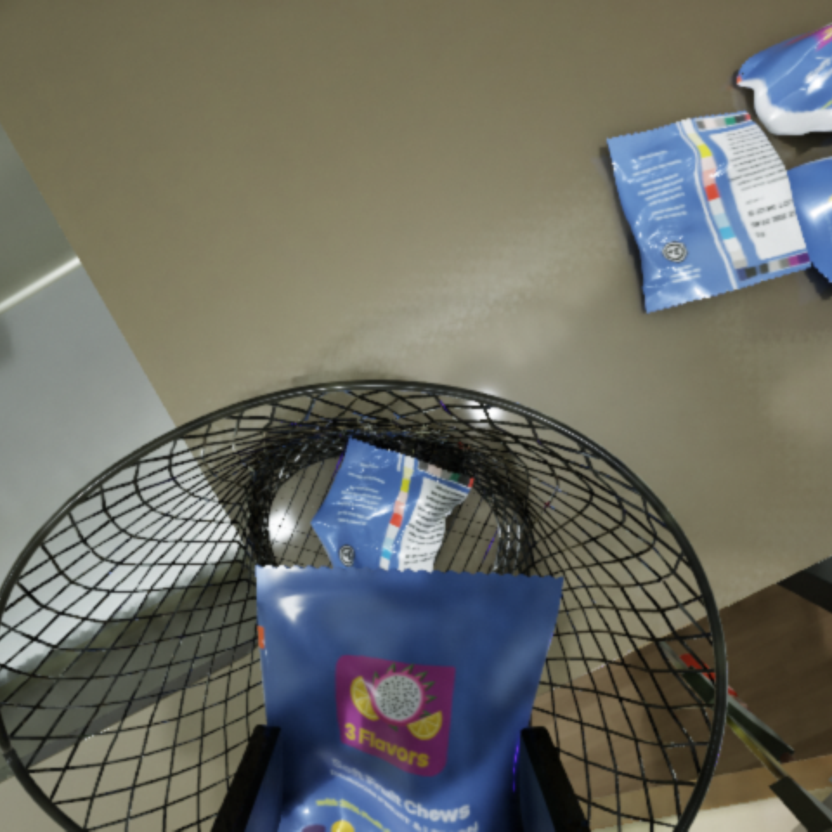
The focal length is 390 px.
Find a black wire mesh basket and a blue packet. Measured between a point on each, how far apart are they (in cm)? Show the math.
Black wire mesh basket: at (40, 534), depth ≈ 10.3 cm
Blue packet: at (451, 663), depth ≈ 8.5 cm
Offset across the image ≈ 10.8 cm
Depth offset = 10.3 - 8.5 = 1.8 cm
Straight-line distance = √(offset across the image² + depth offset²) = √(10.8² + 1.8²) = 10.9 cm
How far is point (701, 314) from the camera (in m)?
0.201
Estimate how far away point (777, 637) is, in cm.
114.2
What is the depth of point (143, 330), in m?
0.209
